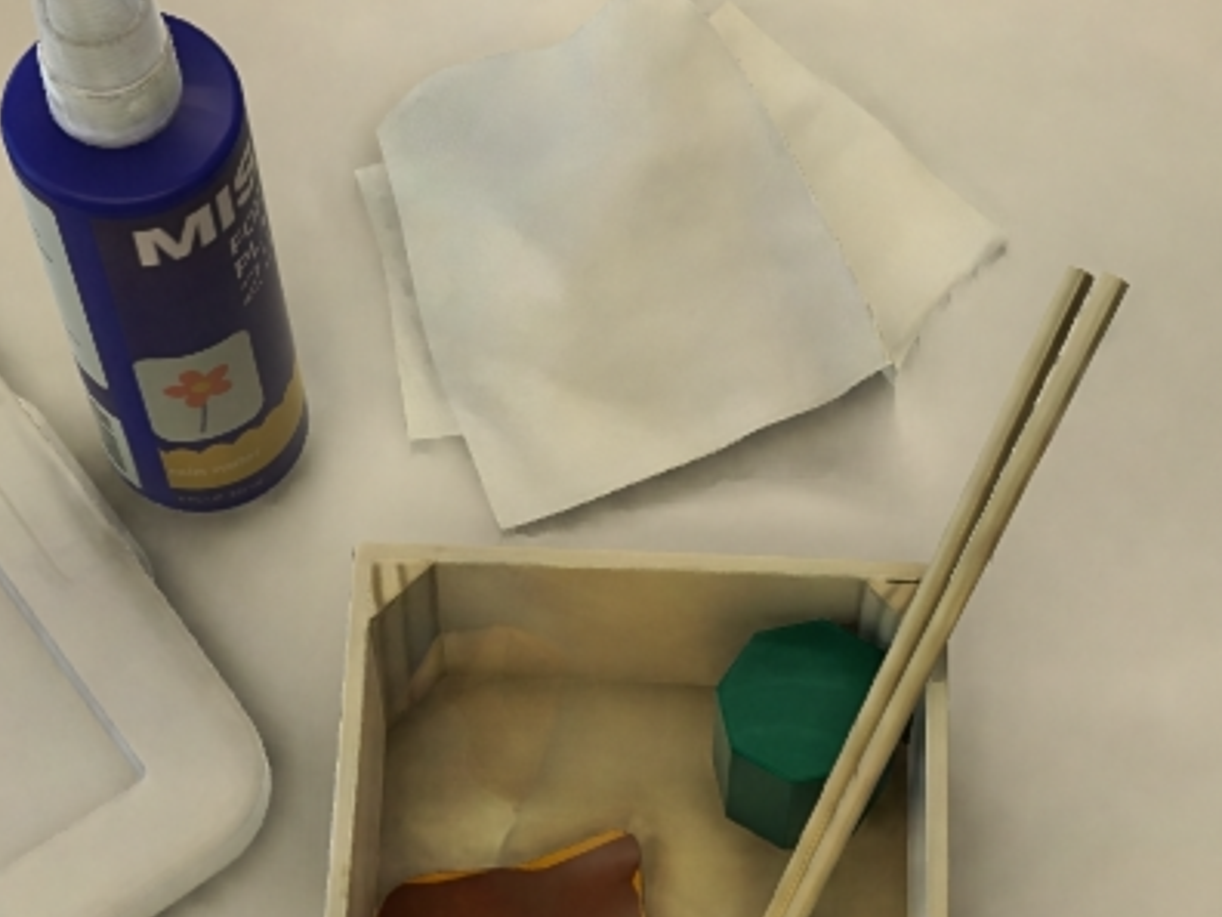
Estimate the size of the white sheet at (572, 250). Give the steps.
Real size ~ 13.7 cm
Edges: (392, 322), (885, 128)
Apparent size = sqrt((885 - 392)**2 + (322 - 128)**2) = 530 px
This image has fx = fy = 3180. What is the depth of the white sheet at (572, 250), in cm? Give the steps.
Depth = focal length * real size / apparent size = 3180 * 13.7 / 530 = 82.2 cm
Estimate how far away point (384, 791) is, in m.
0.743
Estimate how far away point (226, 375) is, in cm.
72.0
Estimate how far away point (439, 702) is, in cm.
75.2
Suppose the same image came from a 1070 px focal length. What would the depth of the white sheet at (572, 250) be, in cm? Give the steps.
Depth = focal length * real size / apparent size = 1070 * 13.7 / 530 = 27.7 cm
